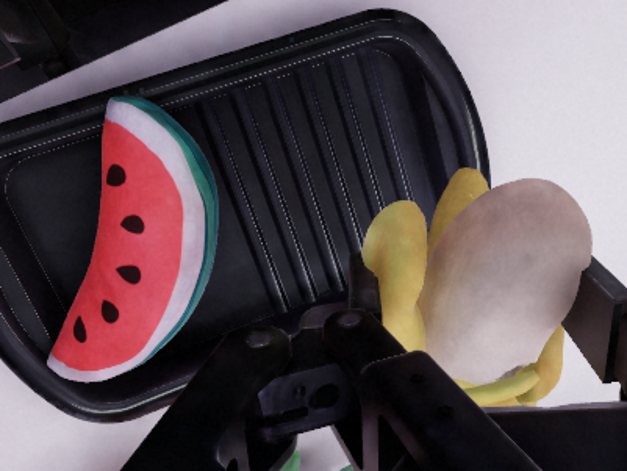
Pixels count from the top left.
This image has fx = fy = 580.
camera to the watermelon plush toy at pixel [161, 193] distance pls
Answer: approx. 250 millimeters
Tell me which of pixel [208, 119] and pixel [186, 388] sits nearer to the lens.
Answer: pixel [186, 388]
The watermelon plush toy at pixel [161, 193] from pixel [544, 50], distance?
Answer: approx. 221 millimeters
How much distance separates the camera from pixel [2, 453]?
Answer: approx. 326 millimeters
Which is closest to the camera between pixel [199, 180] and pixel [25, 448]?
Answer: pixel [199, 180]
